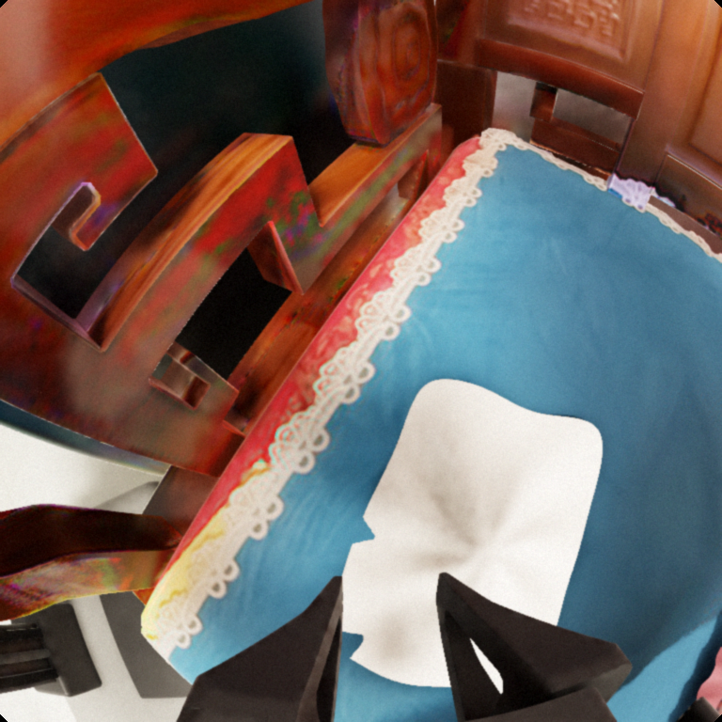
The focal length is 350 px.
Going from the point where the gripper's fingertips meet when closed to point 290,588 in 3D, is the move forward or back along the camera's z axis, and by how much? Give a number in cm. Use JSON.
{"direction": "forward", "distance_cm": 6.1}

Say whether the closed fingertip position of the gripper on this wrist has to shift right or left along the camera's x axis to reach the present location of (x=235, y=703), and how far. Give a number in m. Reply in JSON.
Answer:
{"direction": "left", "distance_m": 0.030}

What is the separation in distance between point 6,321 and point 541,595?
0.267m

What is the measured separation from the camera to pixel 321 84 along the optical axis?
0.329m

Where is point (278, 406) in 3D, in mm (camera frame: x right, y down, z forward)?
(-53, 30, 220)

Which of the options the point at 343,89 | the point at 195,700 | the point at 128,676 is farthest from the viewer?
the point at 128,676

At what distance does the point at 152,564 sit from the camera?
0.564 ft

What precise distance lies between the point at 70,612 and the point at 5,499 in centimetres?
74.1

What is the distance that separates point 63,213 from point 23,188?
0.032m

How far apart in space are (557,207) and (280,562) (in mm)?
359

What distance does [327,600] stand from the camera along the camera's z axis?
8.2cm

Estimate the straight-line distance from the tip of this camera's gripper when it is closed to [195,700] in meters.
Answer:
0.088

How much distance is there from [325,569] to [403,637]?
6.0 centimetres

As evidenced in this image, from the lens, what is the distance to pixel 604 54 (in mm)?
172

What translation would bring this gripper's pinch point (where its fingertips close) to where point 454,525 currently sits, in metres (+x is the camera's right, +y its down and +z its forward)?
(0.038, 0.004, 0.056)

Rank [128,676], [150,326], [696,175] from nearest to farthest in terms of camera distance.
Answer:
[150,326]
[696,175]
[128,676]

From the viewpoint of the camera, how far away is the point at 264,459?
205 millimetres

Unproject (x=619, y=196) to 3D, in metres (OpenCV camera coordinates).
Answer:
(0.273, -0.175, 0.268)

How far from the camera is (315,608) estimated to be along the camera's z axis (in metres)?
0.076

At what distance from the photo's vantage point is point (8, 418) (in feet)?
0.610

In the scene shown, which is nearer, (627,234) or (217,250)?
(217,250)

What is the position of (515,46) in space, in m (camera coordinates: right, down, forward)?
(0.148, -0.302, 0.213)

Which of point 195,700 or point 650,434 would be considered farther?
point 650,434

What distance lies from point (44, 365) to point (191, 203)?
88 mm

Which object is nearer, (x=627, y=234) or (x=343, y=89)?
(x=343, y=89)

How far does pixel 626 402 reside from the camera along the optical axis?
7.46 inches

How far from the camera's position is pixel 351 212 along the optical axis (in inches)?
8.38
